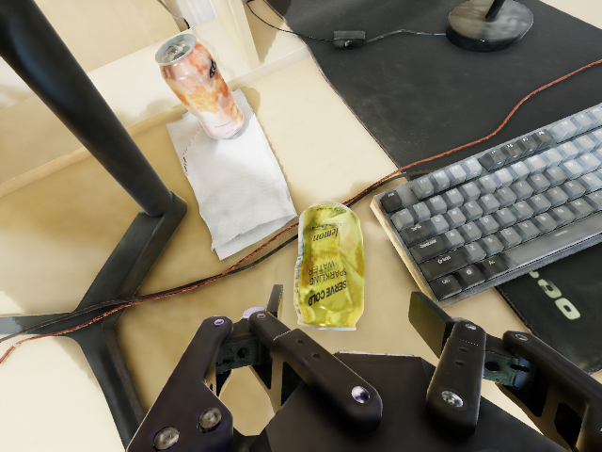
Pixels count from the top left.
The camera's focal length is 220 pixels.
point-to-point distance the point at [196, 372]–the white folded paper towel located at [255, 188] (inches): 10.1
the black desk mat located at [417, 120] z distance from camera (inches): 13.0
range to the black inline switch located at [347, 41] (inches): 15.6
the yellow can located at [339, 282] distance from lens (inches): 7.6
